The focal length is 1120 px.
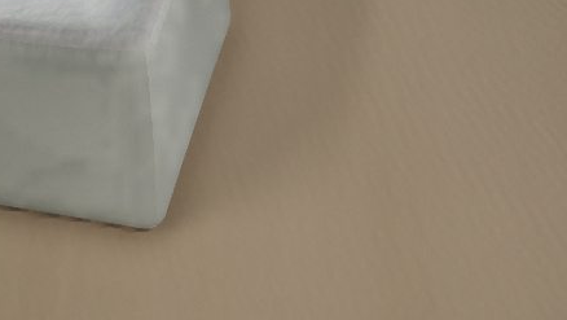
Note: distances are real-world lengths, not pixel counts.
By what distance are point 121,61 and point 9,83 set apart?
2.9cm

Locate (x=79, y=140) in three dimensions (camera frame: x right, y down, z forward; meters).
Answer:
(-0.048, -0.005, 0.261)

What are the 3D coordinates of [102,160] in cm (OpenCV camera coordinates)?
(-4.3, 0.0, 26.4)

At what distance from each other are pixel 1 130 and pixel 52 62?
0.026 meters

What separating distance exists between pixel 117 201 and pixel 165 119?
1.03 inches

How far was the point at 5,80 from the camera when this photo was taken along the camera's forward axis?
25.3 centimetres

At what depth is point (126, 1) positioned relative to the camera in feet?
0.826

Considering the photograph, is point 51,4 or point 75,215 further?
point 75,215

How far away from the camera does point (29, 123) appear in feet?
0.854

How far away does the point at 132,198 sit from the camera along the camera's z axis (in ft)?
0.892

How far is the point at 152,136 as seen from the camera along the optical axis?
0.847ft

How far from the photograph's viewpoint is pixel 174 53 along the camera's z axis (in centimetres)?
26.3

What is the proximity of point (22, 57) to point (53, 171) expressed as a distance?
0.034 metres

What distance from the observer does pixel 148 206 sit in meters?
0.274

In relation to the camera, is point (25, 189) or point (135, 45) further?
point (25, 189)

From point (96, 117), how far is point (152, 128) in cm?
1.3

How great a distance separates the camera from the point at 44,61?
0.248 meters

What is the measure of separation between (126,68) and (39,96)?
0.95 inches

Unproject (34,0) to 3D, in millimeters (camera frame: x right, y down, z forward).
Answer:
(-58, -37, 257)

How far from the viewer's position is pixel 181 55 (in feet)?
0.891
